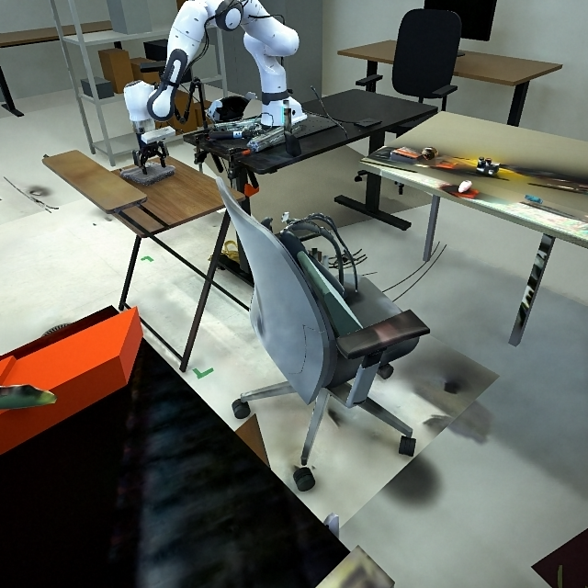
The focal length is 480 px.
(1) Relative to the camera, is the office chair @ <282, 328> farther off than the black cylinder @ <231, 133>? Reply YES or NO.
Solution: NO
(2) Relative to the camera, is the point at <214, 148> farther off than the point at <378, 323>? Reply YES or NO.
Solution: YES
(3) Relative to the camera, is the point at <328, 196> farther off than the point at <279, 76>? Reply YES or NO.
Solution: YES
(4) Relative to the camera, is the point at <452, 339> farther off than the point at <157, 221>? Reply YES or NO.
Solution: YES
